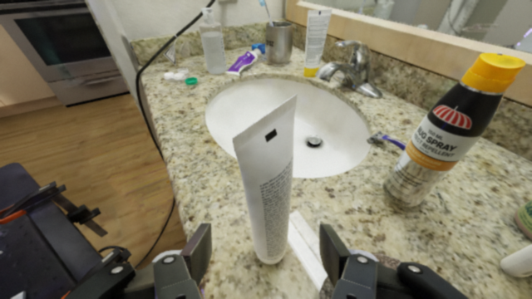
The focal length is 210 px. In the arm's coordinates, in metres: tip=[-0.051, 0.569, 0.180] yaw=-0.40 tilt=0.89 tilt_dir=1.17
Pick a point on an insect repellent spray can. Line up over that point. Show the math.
Insect repellent spray can: at (435, 144)
Where the gripper would land: (266, 283)
Gap right in the picture ≈ 0.182 m
Gap up in the picture ≈ 0.101 m
Picture right, in the arm's axes = (cos(yaw), sin(yaw)) = (cos(-0.40), sin(-0.40)) = (0.921, -0.389)
Picture up, in the arm's axes = (-sin(yaw), cos(yaw)) = (0.389, 0.921)
Move = gap right · picture right + gap up · picture up = 0.182 · (0.921, -0.389) + 0.101 · (0.389, 0.921) = (0.207, 0.022) m
Goal = tip + move = (-0.051, 0.569) + (0.207, 0.022) = (0.156, 0.591) m
Length of the move = √(0.207² + 0.022²) = 0.208 m
Lined up already (within 0.02 m)? 0.208 ≥ 0.02, so no
